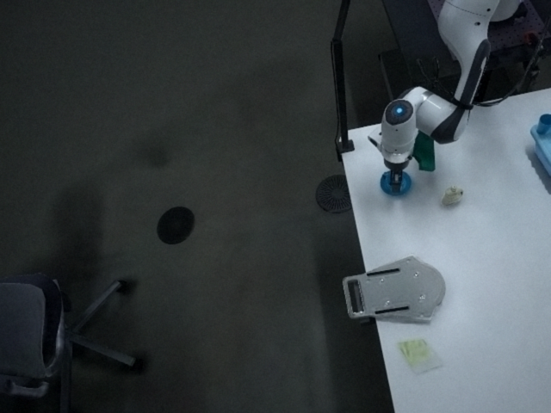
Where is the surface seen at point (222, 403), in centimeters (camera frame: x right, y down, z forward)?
(-22.6, 83.8, 186.1)

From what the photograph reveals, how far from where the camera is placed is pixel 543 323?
3.771 ft

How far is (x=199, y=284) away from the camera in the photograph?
213.2 cm

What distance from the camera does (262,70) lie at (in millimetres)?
2680

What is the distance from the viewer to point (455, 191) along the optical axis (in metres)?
1.28

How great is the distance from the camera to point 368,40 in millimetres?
2602

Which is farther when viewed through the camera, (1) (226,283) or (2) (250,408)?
(1) (226,283)

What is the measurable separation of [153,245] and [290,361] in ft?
3.07

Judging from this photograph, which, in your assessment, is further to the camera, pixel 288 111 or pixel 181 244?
pixel 288 111

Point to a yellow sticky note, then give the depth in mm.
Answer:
(414, 354), 1181 mm

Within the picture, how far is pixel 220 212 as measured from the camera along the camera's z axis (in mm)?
2290

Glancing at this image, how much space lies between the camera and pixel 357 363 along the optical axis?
181.6 cm

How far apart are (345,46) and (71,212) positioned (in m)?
1.88

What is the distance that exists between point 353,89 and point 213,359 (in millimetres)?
1604

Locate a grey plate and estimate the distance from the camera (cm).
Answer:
(413, 286), 124.4 cm

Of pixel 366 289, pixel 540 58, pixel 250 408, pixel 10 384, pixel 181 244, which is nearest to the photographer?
pixel 366 289

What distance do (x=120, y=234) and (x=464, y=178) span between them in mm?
1760

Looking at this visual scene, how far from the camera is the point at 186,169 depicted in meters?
2.46

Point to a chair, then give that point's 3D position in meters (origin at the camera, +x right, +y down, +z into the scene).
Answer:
[40, 329], at (-0.905, 0.475, 1.680)

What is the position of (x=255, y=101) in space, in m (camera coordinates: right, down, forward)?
(-0.120, -0.624, 2.583)
